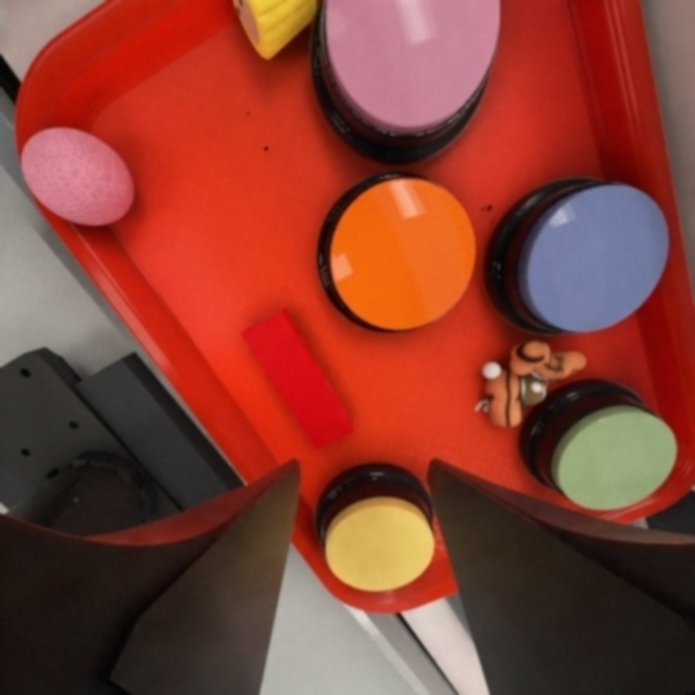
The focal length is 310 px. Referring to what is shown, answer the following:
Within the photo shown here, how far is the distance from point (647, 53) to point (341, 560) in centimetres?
31.6

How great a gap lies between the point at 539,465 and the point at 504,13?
253mm

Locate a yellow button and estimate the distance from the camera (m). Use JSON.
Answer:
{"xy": [384, 528], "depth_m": 0.194}

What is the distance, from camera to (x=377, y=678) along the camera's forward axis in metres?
0.335

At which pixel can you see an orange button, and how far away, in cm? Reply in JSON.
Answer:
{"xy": [425, 257], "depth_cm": 14.7}

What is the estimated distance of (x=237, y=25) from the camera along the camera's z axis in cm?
15.1

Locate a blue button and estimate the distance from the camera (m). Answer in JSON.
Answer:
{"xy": [616, 237], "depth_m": 0.148}

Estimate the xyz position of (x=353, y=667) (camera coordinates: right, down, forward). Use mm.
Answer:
(6, 333, 328)

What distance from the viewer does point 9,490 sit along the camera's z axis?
0.213 metres

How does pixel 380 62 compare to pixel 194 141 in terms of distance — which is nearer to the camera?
pixel 380 62

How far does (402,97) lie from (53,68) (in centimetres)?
15.8

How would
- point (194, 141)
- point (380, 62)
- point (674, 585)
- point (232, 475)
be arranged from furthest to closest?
1. point (232, 475)
2. point (194, 141)
3. point (380, 62)
4. point (674, 585)

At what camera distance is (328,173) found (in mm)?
171

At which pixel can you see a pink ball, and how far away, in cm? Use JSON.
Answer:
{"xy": [95, 173], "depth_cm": 13.8}

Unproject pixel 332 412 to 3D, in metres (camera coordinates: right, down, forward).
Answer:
(-0.009, 0.040, 0.197)

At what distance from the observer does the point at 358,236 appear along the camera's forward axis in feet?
0.477

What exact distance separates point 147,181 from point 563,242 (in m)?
0.214

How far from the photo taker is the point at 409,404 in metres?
0.213

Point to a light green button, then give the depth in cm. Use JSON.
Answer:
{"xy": [609, 447], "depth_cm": 18.4}

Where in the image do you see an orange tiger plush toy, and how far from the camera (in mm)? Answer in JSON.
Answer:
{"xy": [505, 400], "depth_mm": 192}

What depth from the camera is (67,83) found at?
0.483 feet

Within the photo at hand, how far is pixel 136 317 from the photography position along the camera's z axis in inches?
6.95

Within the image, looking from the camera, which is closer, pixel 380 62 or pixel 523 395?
pixel 380 62
